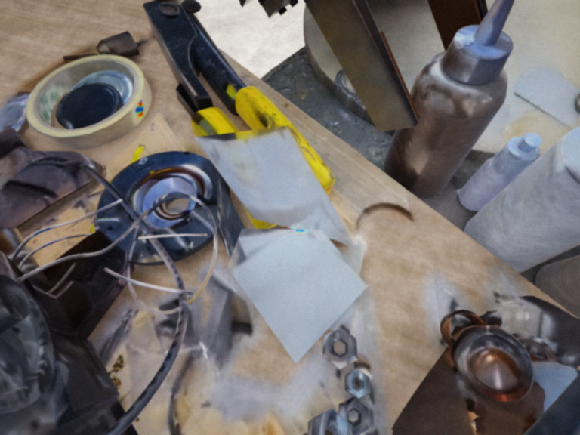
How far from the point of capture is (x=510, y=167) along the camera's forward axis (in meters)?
0.176

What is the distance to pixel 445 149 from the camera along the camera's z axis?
0.175 metres

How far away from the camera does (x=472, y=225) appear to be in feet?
0.655

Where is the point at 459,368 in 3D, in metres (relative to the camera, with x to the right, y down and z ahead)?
(0.086, 0.076, 0.146)

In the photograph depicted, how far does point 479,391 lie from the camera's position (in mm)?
141

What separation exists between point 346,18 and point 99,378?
0.667 feet

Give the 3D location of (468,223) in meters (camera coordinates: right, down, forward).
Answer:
(0.128, 0.005, 0.208)

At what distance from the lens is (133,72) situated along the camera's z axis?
24.9cm

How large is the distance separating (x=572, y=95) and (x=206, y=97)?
0.310 metres

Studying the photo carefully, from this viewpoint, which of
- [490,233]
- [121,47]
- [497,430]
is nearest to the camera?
[497,430]

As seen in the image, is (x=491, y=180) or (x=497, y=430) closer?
(x=497, y=430)

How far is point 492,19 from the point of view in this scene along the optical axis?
127 mm

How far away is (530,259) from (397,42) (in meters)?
0.239

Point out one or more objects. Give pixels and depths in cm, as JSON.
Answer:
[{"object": "white sheet", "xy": [557, 103], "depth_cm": 24.8}, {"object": "small round metallic cup", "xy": [493, 368], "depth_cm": 14.4}, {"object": "pale grey sheet", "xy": [272, 276], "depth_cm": 16.5}]

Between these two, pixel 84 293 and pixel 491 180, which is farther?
pixel 491 180

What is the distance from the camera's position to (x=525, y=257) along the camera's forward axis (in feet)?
0.561

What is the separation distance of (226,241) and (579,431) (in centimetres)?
16.1

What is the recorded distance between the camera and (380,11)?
31.8 centimetres
